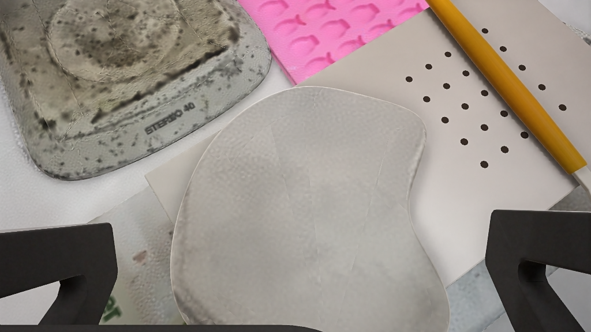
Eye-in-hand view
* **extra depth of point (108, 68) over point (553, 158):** 16.2 cm.
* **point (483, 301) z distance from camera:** 19.4 cm.
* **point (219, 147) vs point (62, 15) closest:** Point (219, 147).
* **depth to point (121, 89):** 30.3 cm.
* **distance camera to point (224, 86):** 31.3 cm.
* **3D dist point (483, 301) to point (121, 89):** 26.0 cm.
